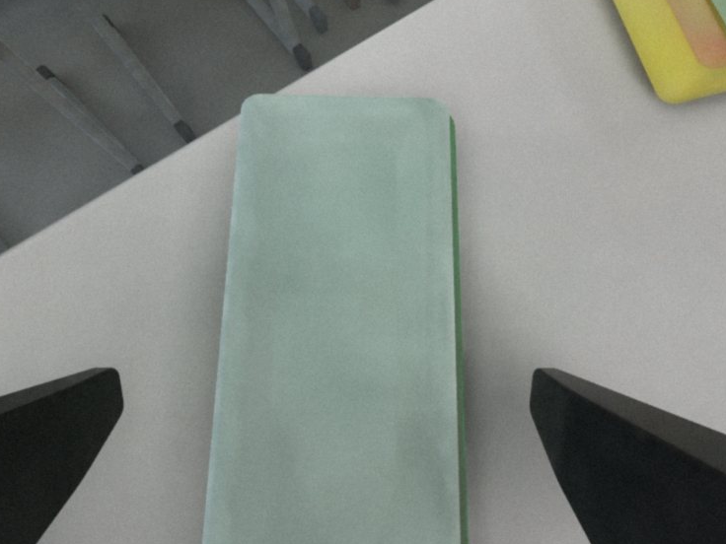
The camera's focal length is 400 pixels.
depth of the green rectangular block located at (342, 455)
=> Close to 9.8 centimeters.
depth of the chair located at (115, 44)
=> Close to 78.9 centimeters.
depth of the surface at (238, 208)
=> Close to 11.3 centimeters.
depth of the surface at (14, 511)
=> Close to 6.2 centimeters.
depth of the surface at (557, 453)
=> Close to 7.3 centimeters.
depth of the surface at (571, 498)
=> Close to 6.9 centimeters.
